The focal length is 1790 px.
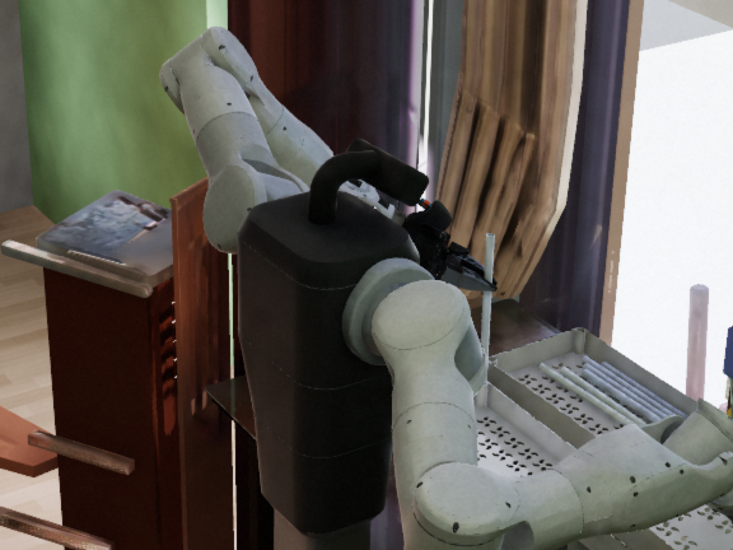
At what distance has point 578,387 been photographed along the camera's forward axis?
2.86 m

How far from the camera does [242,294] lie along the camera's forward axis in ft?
7.32

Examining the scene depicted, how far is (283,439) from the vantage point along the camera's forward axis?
88.56 inches

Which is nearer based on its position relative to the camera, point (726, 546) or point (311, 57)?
point (726, 546)

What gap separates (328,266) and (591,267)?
3.621 feet

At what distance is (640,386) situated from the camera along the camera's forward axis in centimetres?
286.3

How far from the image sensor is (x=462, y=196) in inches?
115.84

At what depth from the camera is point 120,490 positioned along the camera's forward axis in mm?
3068

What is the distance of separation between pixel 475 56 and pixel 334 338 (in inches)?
33.20

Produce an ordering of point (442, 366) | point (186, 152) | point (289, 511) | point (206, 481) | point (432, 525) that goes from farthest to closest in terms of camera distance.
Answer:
point (186, 152)
point (206, 481)
point (289, 511)
point (442, 366)
point (432, 525)

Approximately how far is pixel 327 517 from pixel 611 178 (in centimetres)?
99.3

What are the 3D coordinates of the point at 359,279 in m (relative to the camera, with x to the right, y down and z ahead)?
(-0.008, 0.005, 2.103)

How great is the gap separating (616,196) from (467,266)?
425mm

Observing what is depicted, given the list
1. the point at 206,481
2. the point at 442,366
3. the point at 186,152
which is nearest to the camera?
the point at 442,366

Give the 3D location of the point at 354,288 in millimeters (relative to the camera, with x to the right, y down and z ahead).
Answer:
(-14, 16, 2102)

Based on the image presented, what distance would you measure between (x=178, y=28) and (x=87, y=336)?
1.31 metres

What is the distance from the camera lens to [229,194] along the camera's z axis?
2324 millimetres

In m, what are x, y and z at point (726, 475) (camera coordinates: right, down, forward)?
(0.388, 0.217, 1.938)

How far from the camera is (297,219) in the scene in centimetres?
216.8

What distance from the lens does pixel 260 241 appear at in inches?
85.26

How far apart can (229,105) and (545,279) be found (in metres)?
0.89

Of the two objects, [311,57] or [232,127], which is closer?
[232,127]

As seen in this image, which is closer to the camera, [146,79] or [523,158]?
[523,158]
